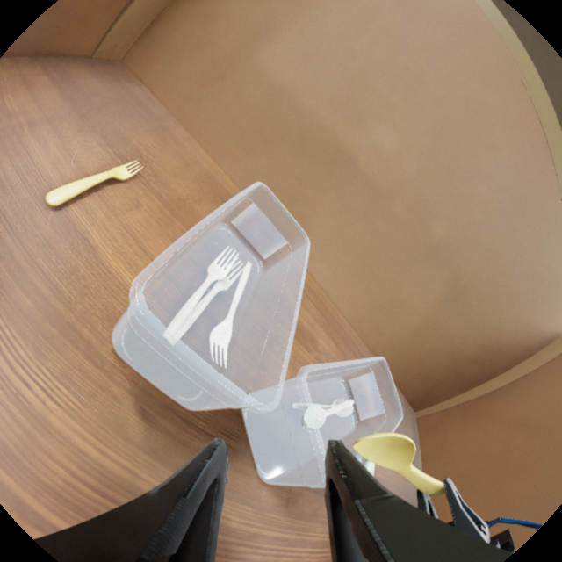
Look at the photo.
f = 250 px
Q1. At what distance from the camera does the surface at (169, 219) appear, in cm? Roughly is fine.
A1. The camera is 31 centimetres from the surface at (169, 219).

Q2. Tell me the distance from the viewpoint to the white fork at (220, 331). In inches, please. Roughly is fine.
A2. Maybe 11 inches.

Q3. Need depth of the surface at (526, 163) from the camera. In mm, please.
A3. Depth: 331 millimetres.

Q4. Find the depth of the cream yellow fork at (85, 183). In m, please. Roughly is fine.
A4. The depth is 0.20 metres.

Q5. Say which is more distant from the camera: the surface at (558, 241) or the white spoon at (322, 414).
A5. Probably the surface at (558, 241).

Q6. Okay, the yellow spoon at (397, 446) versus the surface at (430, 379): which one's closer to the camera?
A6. That's the yellow spoon at (397, 446).

